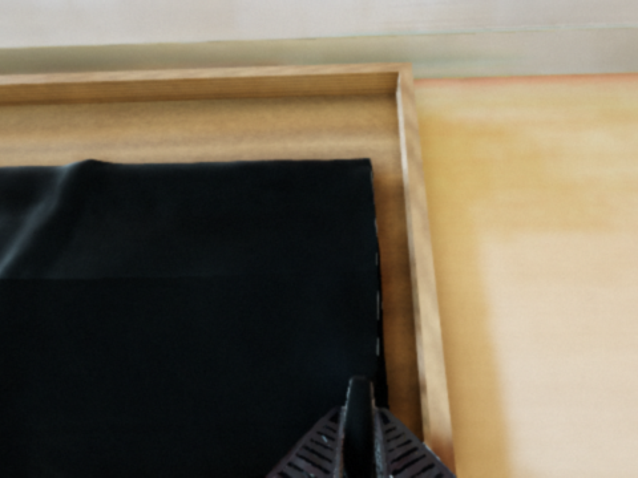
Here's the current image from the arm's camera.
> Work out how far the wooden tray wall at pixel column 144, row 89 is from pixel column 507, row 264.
24.7 cm
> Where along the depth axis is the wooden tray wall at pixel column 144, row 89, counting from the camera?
21.3 cm
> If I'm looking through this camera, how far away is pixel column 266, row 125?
20.2 cm
